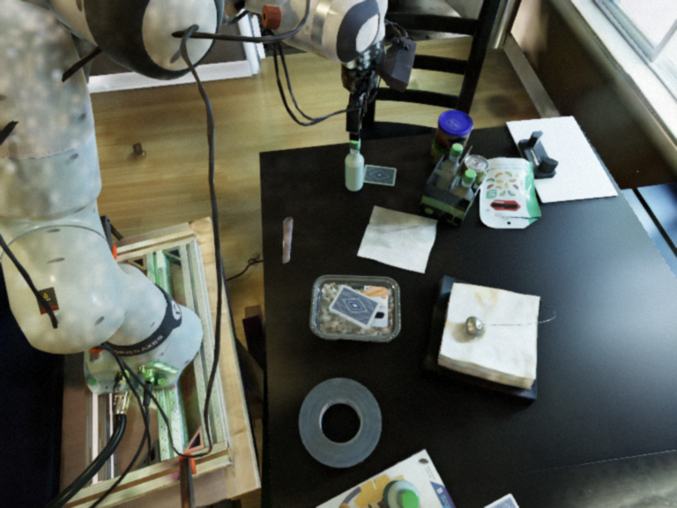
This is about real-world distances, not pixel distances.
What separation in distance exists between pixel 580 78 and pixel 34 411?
2.385 meters

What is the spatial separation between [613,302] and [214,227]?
36.55 inches

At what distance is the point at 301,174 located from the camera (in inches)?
43.29

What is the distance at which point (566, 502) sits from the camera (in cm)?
70.7

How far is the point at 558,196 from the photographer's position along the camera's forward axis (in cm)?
103.5

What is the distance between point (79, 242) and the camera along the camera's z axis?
1.502 ft

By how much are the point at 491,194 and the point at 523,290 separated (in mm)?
272

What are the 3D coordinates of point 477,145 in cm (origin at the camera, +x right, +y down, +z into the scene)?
(39.8, -31.0, 113.9)

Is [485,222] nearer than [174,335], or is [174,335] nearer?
[174,335]

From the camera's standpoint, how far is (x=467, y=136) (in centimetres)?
101.1

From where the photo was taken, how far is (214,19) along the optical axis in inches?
12.65

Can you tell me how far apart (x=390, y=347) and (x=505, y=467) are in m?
0.302

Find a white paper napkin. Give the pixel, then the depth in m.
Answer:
(394, 234), 0.991 m

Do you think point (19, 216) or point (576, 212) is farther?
point (576, 212)

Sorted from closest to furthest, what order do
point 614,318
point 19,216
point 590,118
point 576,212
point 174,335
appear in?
point 19,216, point 174,335, point 614,318, point 576,212, point 590,118

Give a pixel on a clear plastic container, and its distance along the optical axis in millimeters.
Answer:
(398, 326), 801 millimeters

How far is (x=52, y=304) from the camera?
1.334 feet

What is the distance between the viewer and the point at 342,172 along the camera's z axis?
1100 millimetres

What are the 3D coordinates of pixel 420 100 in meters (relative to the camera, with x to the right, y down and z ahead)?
(0.309, -0.579, 1.503)
